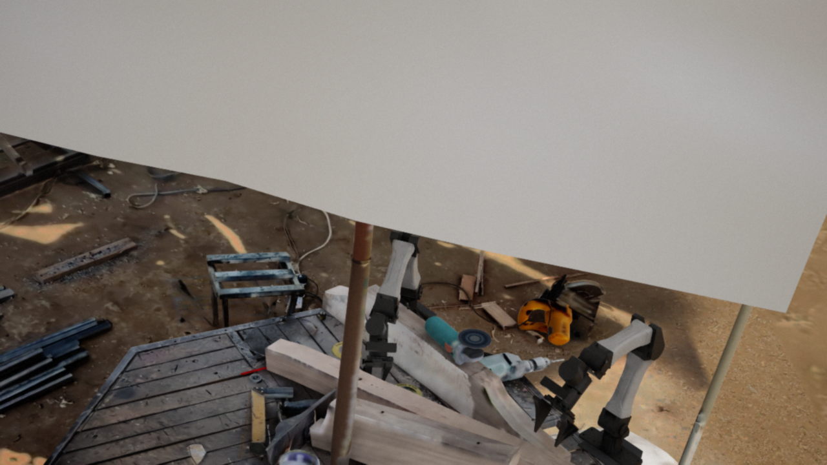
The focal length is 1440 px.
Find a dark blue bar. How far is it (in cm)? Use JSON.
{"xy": [106, 325], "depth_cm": 566.8}
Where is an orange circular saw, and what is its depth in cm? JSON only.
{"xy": [571, 306], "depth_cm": 598.2}
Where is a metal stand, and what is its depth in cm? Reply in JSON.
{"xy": [290, 279], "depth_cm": 564.5}
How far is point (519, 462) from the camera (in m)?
3.919
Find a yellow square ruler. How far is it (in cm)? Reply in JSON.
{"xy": [276, 392], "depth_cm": 430.8}
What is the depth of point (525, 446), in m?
3.955
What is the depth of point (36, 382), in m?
5.340
